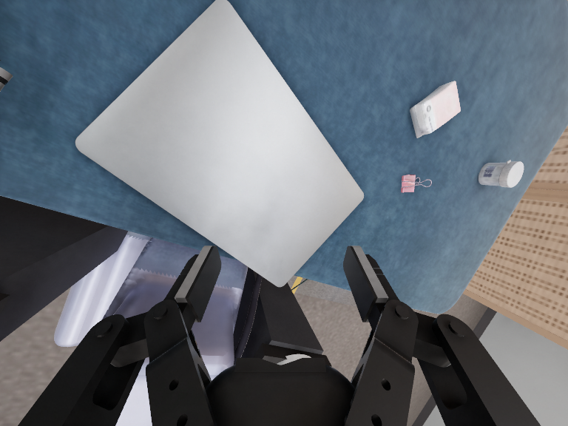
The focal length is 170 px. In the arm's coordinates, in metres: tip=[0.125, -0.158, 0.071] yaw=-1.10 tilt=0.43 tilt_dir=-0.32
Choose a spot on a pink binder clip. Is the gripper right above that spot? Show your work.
Pink binder clip: at (407, 184)
Going straight down, the gripper lands at: (255, 209)
Error right in the image ≈ 0.289 m
Error up in the image ≈ 0.023 m
Image right, in the arm's axes = (cos(yaw), sin(yaw)) = (cos(-1.10), sin(-1.10)) = (0.454, -0.891)
Image up, in the arm's axes = (-sin(yaw), cos(yaw)) = (0.891, 0.454)
Move = error right * image right + error up * image up = 0.289 * (0.454, -0.891) + 0.023 * (0.891, 0.454) = (0.152, -0.247) m
Goal = tip + move = (0.125, -0.158) + (0.152, -0.247) = (0.277, -0.405) m
Distance to move = sqrt(0.152^2 + (-0.247)^2) = 0.290 m
Lined up (within 0.02 m)? 0.290 >= 0.02, so no
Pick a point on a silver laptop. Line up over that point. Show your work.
Silver laptop: at (193, 146)
Going straight down, the gripper lands at: (255, 209)
Error right in the image ≈ -0.067 m
Error up in the image ≈ 0.079 m
Image right, in the arm's axes = (cos(yaw), sin(yaw)) = (cos(-1.10), sin(-1.10)) = (0.454, -0.891)
Image up, in the arm's axes = (-sin(yaw), cos(yaw)) = (0.891, 0.454)
Move = error right * image right + error up * image up = -0.067 * (0.454, -0.891) + 0.079 * (0.891, 0.454) = (0.040, 0.096) m
Goal = tip + move = (0.125, -0.158) + (0.040, 0.096) = (0.165, -0.062) m
Distance to move = sqrt(0.040^2 + 0.096^2) = 0.104 m
Lined up before the move (within 0.02 m)? 0.104 >= 0.02, so no
